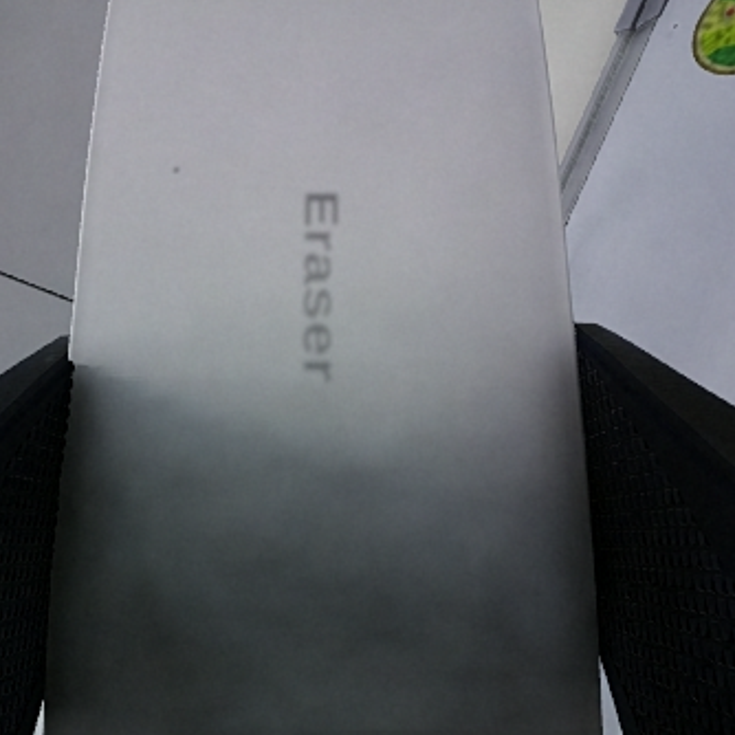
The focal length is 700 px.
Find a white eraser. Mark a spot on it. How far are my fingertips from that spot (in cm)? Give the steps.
Where the fingertips would meet: at (328, 388), depth: about 9.6 cm
White eraser: at (304, 469), depth: about 7.7 cm
Ahead = object depth - fingertip depth = 7.7 - 9.6 = -1.9 cm
Right of the fingertips: about -0.2 cm
Down from the fingertips: about 0.7 cm
Distance = sqrt(ahead^2 + right^2 + down^2) = sqrt((-1.9)^2 + (-0.2)^2 + 0.7^2) = 2.0 cm
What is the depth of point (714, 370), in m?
0.23
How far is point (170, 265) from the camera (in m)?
0.08
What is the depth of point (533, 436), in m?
0.08
